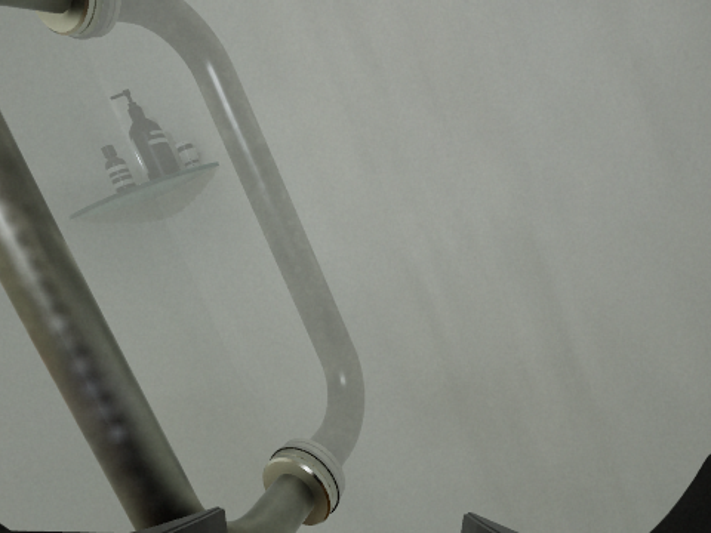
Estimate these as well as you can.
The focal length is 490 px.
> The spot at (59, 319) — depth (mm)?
132 millimeters
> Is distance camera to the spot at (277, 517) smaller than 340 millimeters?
yes
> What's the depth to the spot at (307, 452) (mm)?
192 millimeters
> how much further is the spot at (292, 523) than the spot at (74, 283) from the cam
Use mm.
40 millimeters
